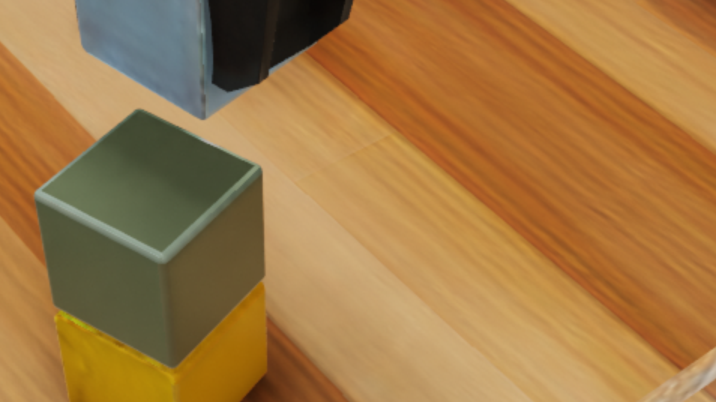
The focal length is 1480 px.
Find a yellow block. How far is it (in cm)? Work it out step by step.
Pixel: (93, 378)
Edges: (67, 395), (266, 367)
Span in pixels = √((266 − 67)² + (395 − 367)²) = 201 px
Physical span ≈ 4.0 cm
Depth = focal length × physical span / span in pixels = 1480 × 4.0 / 201 = 29.5 cm
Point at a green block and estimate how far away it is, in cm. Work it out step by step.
Pixel: (185, 218)
Edges: (49, 178), (254, 287)
Span in pixels = √((254 − 49)² + (287 − 178)²) = 232 px
Physical span ≈ 4.4 cm
Depth = focal length × physical span / span in pixels = 1480 × 4.4 / 232 = 28.1 cm
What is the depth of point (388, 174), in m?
0.356
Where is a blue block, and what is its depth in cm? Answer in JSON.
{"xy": [171, 29], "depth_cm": 23.6}
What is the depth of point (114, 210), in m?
0.257
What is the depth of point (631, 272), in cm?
33.8
